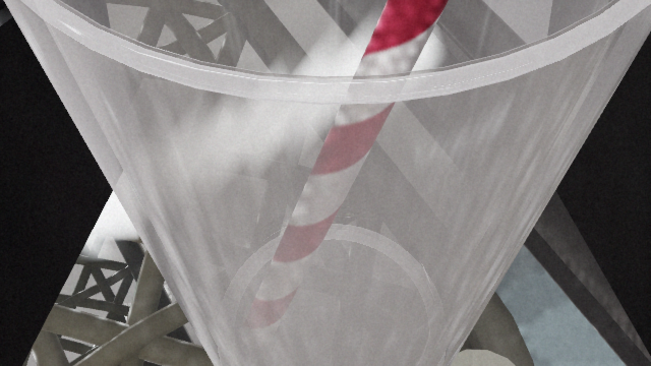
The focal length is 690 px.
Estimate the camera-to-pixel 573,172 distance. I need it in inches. Roughly 3.2 inches
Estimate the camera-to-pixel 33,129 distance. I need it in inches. Roughly 2.6 inches
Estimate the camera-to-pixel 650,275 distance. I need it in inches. Roughly 2.5 inches
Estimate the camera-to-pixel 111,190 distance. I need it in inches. Roughly 3.5 inches
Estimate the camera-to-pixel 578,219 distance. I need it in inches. Roughly 3.2 inches
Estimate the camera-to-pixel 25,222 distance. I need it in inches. Roughly 2.5 inches
